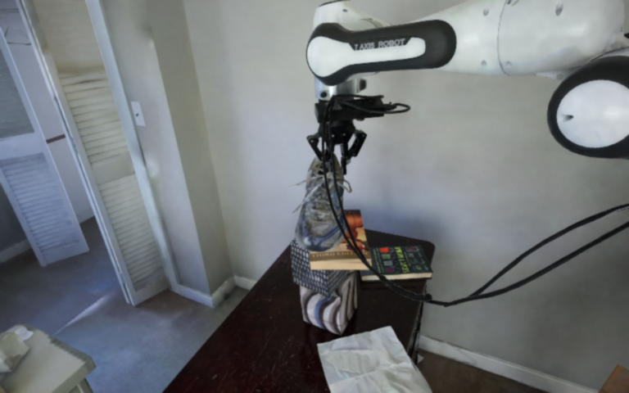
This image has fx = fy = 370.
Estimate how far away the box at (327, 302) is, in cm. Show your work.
Real span ≈ 15.7 cm
Opposite edges: (301, 303), (357, 301)
Span in the image = √((357 − 301)² + (303 − 301)²) = 56 px
Distance from the camera = focal length × real span ÷ span in the image = 370 × 15.7 ÷ 56 = 103.7 cm
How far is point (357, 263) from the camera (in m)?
0.791
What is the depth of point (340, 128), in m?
0.810
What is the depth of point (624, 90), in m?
0.350
